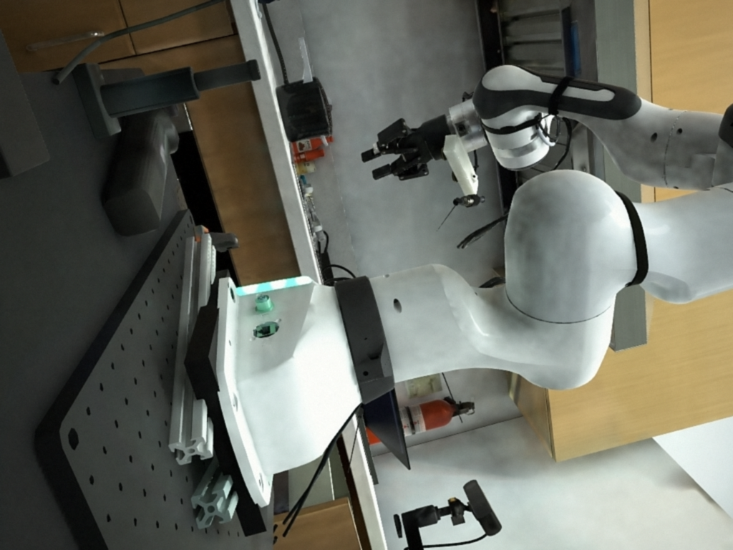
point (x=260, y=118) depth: 101 centimeters.
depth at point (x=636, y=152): 87 centimeters.
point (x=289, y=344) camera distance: 52 centimeters.
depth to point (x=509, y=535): 157 centimeters.
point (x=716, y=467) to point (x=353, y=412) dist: 201 centimeters.
